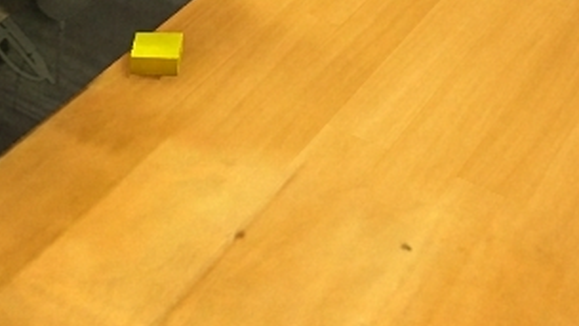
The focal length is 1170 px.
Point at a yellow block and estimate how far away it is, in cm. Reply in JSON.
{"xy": [151, 44], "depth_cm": 72.9}
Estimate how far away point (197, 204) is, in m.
0.64
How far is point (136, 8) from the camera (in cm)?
232.7
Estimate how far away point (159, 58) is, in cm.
71.9
